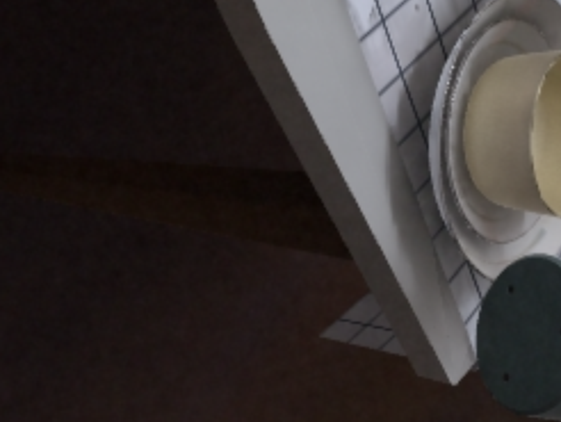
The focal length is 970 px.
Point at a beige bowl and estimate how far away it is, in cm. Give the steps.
Location: (527, 147)
Endpoints: (535, 53), (535, 213)
Apparent size = 213 - 53 = 160 px
Physical size ≈ 10.2 cm
Depth = focal length * physical size / apparent size = 970 * 10.2 / 160 = 61.8 cm
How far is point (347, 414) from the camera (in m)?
1.736
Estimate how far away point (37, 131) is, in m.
1.248
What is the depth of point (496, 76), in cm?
62.2
